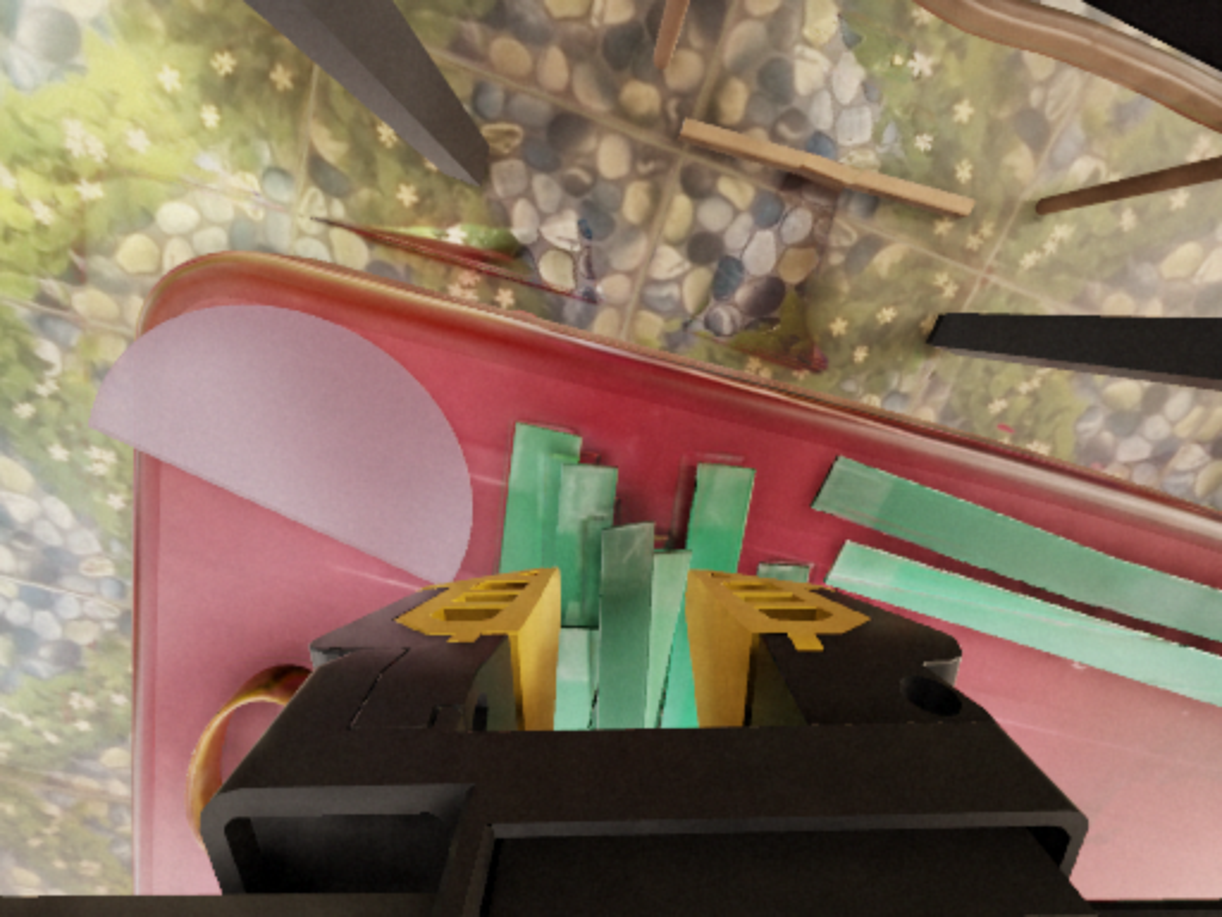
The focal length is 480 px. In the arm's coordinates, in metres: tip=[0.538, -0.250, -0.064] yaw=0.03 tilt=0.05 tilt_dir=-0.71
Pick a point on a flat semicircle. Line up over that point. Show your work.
Flat semicircle: at (344, 421)
Going straight down, the gripper lands at: (622, 586)
Offset right in the picture ~ -0.073 m
Offset up in the picture ~ 0.044 m
Picture right, in the arm's axes = (cos(yaw), sin(yaw)) = (cos(0.03), sin(0.03)) = (1.000, 0.030)
Picture up, in the arm's axes = (-sin(yaw), cos(yaw)) = (-0.030, 1.000)
Move = offset right * picture right + offset up * picture up = -0.073 * (1.000, 0.030) + 0.044 * (-0.030, 1.000) = (-0.074, 0.042) m
New position = tip + move = (0.538, -0.250) + (-0.074, 0.042) = (0.464, -0.208) m
Distance to move = sqrt((-0.074)**2 + 0.042**2) = 0.085 m
Lined up before the move (within 0.02 m)? 0.085 >= 0.02, so no
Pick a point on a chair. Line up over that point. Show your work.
Chair: at (1017, 22)
Going straight down, the gripper lands at: (622, 586)
Offset right in the picture ~ 0.198 m
Offset up in the picture ~ 0.204 m
Picture right, in the arm's axes = (cos(yaw), sin(yaw)) = (cos(0.03), sin(0.03)) = (1.000, 0.030)
Picture up, in the arm's axes = (-sin(yaw), cos(yaw)) = (-0.030, 1.000)
Move = offset right * picture right + offset up * picture up = 0.198 * (1.000, 0.030) + 0.204 * (-0.030, 1.000) = (0.192, 0.210) m
New position = tip + move = (0.538, -0.250) + (0.192, 0.210) = (0.730, -0.040) m
Distance to move = sqrt(0.192**2 + 0.210**2) = 0.285 m
Lined up before the move (within 0.02 m)? 0.285 >= 0.02, so no
